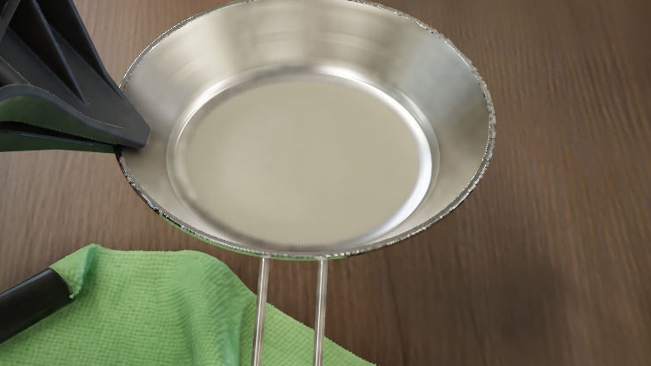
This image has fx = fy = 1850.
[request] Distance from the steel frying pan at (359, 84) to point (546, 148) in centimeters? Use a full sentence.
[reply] The real-world distance between point (546, 148) and the steel frying pan at (359, 84) is approximately 11.9 centimetres.
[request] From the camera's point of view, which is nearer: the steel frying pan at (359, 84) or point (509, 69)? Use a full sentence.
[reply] Between the steel frying pan at (359, 84) and point (509, 69), the one more in the foreground is the steel frying pan at (359, 84).
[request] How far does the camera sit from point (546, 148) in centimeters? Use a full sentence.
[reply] Seen from the camera, point (546, 148) lies at a depth of 79.3 centimetres.
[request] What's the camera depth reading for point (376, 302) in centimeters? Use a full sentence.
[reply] Looking through the camera, point (376, 302) is about 72.6 centimetres away.
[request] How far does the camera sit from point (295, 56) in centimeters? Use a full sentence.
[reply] Point (295, 56) sits 71.3 centimetres from the camera.
